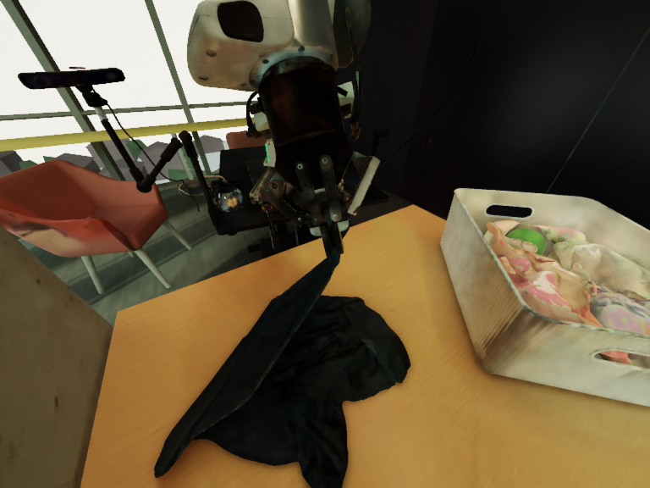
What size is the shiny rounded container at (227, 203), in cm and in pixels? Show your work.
Actual size ~ 8.0 cm
Edge pixels: (218, 201), (242, 195)
Size in pixels = sqrt((242 - 218)**2 + (201 - 195)**2) = 25 px
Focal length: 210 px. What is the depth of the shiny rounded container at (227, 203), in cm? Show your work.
Distance = focal length * actual size / size in pixels = 210 * 8.0 / 25 = 67.2 cm
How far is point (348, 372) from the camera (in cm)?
34.8
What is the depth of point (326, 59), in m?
0.192
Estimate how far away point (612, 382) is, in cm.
28.8
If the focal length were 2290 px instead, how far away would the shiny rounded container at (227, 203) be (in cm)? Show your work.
Distance = focal length * actual size / size in pixels = 2290 * 8.0 / 25 = 732.8 cm
